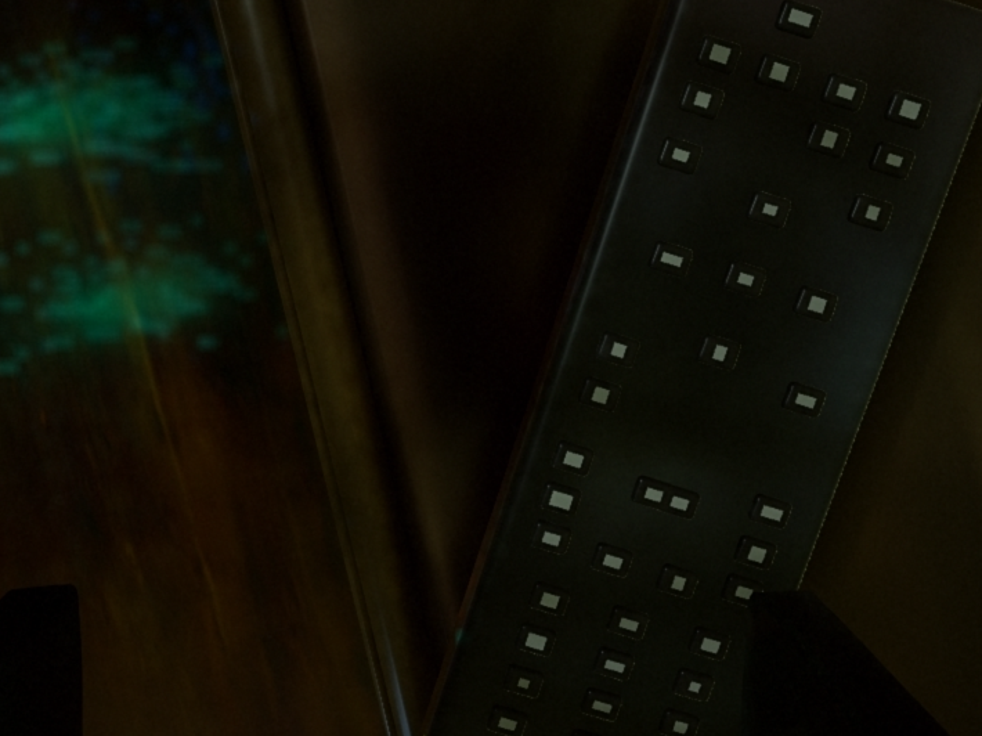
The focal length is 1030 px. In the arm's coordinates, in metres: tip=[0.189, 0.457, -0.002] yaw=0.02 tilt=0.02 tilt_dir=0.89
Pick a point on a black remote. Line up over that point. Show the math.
Black remote: at (703, 419)
Where the gripper would land: (408, 472)
Error right in the image ≈ 0.047 m
Error up in the image ≈ 0.016 m
Image right, in the arm's axes = (cos(yaw), sin(yaw)) = (cos(0.02), sin(0.02)) = (1.000, 0.020)
Image up, in the arm's axes = (-sin(yaw), cos(yaw)) = (-0.020, 1.000)
Move = error right × image right + error up × image up = 0.047 × (1.000, 0.020) + 0.016 × (-0.020, 1.000) = (0.047, 0.017) m
New position = tip + move = (0.189, 0.457) + (0.047, 0.017) = (0.236, 0.474) m
Length of the move = √(0.047² + 0.017²) = 0.050 m
Lined up before the move (within 0.02 m)? 0.050 ≥ 0.02, so no
